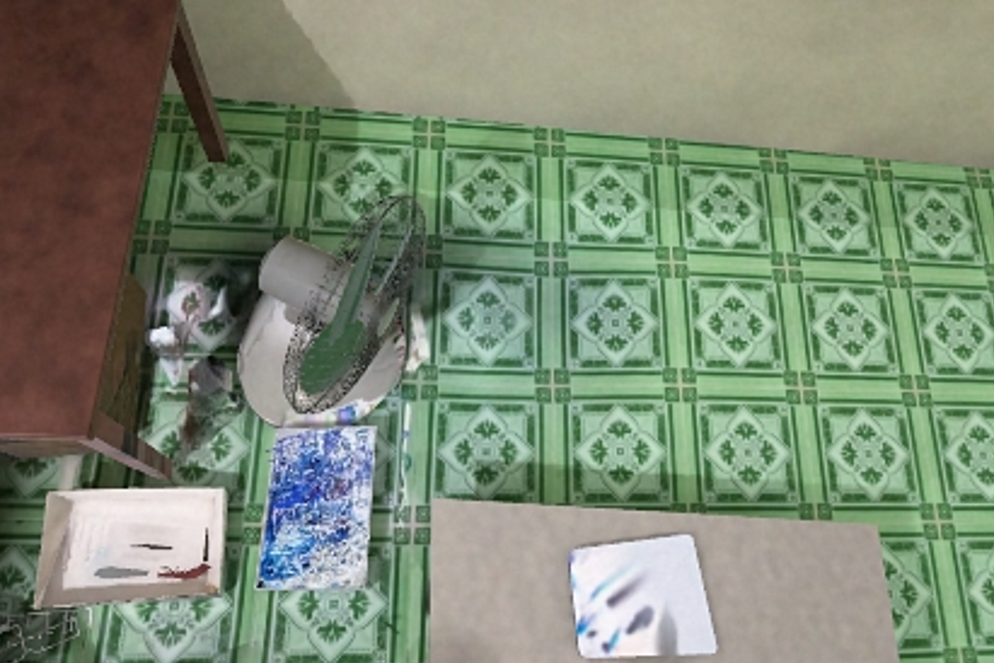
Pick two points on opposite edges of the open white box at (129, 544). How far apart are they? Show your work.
Actual span ≈ 20.6 cm
Endpoints: (129, 489), (131, 602)
Span in the image = √((131 - 129)² + (602 - 489)²) = 113 px
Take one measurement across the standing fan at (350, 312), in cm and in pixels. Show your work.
Actual span ≈ 30.9 cm
Endpoints: (261, 297), (403, 322)
Span in the image = √((403 - 261)² + (322 - 297)²) = 144 px
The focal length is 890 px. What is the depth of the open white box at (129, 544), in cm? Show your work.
Depth = focal length × actual span / span in the image = 890 × 20.6 / 113 = 162.2 cm
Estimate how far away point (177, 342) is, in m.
1.883
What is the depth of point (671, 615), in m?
1.655
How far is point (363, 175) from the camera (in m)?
2.119
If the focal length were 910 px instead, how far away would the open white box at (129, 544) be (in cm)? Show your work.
Depth = focal length × actual span / span in the image = 910 × 20.6 / 113 = 165.9 cm
